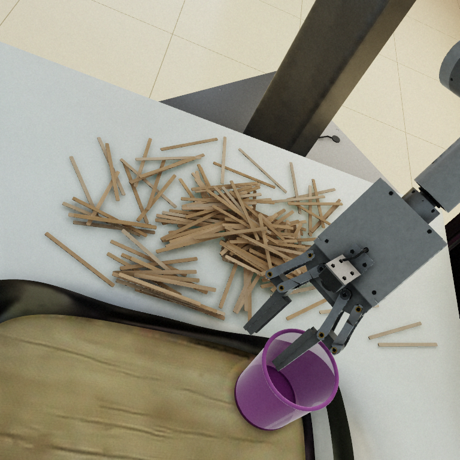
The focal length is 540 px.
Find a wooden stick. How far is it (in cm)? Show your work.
Pixel: (130, 277)
Edge pixels: (118, 273), (200, 304)
Size in pixels = √((200 - 118)² + (304 - 273)²) = 88 px
Actual size ≈ 10.8 cm
Depth = focal length · actual size / size in pixels = 540 · 10.8 / 88 = 66.3 cm
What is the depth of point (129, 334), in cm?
62.9
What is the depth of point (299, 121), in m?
1.261
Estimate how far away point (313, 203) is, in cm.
86.7
